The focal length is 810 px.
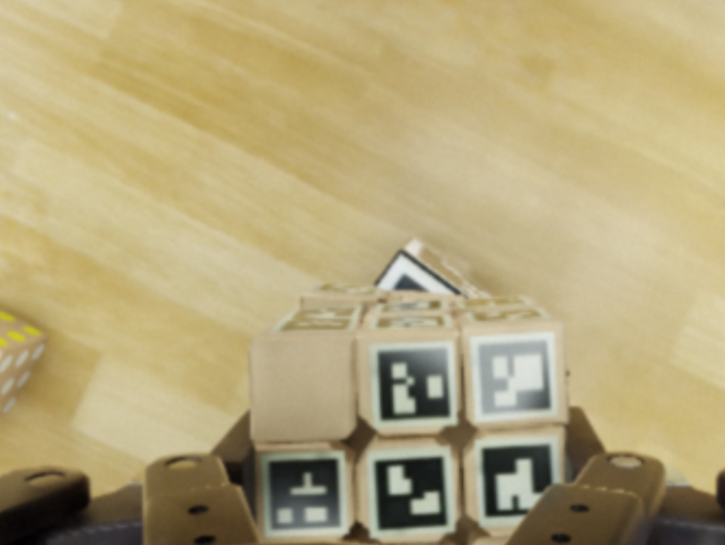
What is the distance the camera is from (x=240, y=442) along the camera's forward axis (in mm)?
150

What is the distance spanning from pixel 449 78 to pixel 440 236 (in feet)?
0.17

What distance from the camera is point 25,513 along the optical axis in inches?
4.65

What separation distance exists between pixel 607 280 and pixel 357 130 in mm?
98

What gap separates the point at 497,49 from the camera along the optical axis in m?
0.26

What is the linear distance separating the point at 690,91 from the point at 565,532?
0.677 feet

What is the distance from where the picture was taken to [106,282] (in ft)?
0.93

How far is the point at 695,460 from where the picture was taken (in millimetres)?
267

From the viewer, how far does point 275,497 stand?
0.485ft

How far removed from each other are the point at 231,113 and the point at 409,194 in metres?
0.07

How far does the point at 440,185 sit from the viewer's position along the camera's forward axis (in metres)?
0.27

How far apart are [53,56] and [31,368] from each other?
0.10m

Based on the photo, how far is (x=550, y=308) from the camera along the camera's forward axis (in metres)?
0.27

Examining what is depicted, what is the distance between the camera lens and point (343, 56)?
26.7 cm

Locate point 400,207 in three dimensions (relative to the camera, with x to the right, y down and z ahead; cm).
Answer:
(1.3, -2.2, 27.0)

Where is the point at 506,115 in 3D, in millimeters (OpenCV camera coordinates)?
(48, -53, 263)

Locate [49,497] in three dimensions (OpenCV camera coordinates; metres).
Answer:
(-0.043, 0.031, 0.121)
